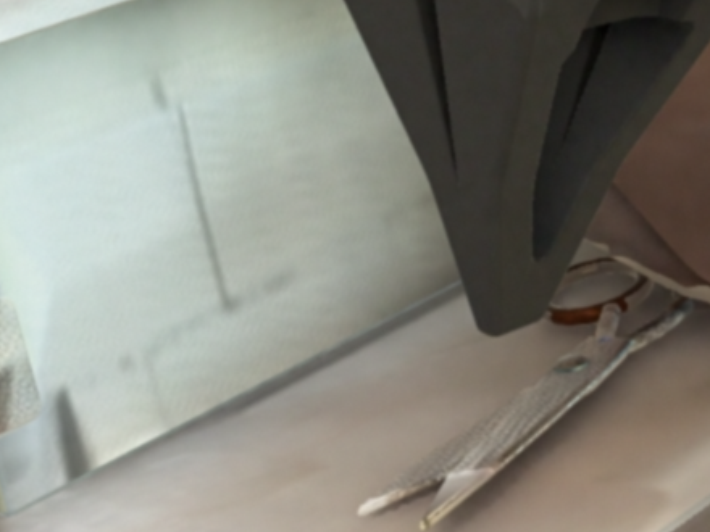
From the lens, the metal scissors near [512, 419] is about 35.7 cm away.
In the real scene, the metal scissors near [512, 419] and pixel [557, 163] are separated by 4.8 cm, point to point.
The camera sees pixel [212, 342] at a depth of 41.7 cm.
